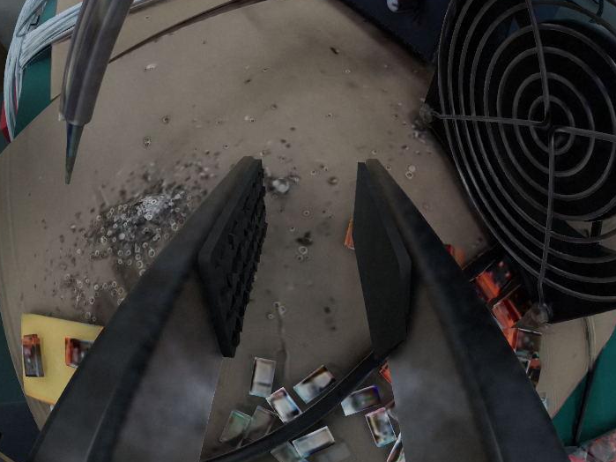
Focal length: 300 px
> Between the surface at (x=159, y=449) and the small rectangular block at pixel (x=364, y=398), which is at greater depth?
The small rectangular block at pixel (x=364, y=398)
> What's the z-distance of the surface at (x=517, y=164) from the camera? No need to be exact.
9 cm
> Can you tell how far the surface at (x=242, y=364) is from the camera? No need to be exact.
10 cm
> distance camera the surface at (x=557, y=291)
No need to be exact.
9 cm
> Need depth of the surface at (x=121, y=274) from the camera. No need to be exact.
11 cm
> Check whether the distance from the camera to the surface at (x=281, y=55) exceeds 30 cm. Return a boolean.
False
